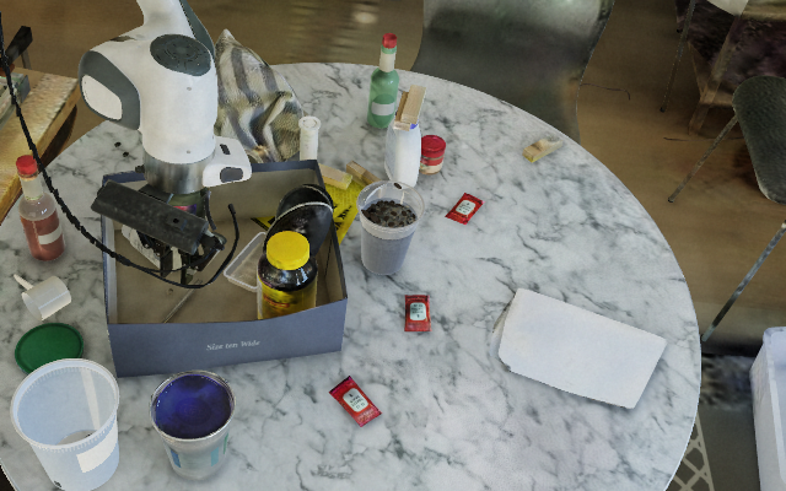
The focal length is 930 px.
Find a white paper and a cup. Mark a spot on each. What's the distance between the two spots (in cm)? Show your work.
White paper: at (550, 334), depth ≈ 133.9 cm
Cup: at (204, 458), depth ≈ 109.7 cm
Difference across the image ≈ 46.5 cm
Depth difference = 133.9 − 109.7 = 24.2 cm
Straight-line distance = √(difference across the image² + depth difference²) = √(46.5² + 24.2²) = 52.4 cm
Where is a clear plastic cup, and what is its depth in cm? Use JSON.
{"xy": [68, 386], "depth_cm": 110.7}
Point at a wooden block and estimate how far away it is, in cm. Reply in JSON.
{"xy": [532, 150], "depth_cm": 159.3}
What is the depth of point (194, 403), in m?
1.09
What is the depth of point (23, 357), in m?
1.23
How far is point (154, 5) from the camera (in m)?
1.16
